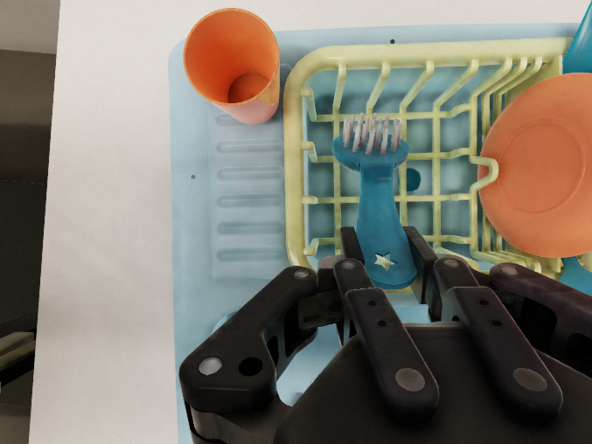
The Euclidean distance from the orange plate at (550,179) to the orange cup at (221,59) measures 7 inches.
